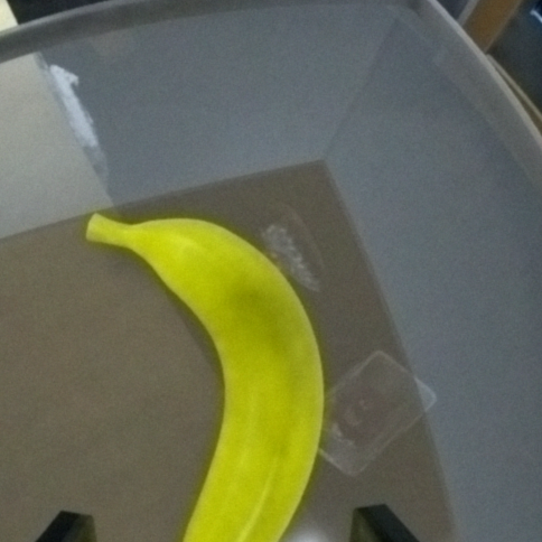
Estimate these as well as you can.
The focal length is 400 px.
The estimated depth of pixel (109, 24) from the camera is 8.4 cm.
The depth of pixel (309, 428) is 13.6 cm.
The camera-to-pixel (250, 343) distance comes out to 13.9 cm.
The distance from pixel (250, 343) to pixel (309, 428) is 3.8 cm.
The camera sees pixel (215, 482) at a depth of 12.8 cm.
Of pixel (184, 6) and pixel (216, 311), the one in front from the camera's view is pixel (184, 6).
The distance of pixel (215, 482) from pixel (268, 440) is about 2.5 cm.
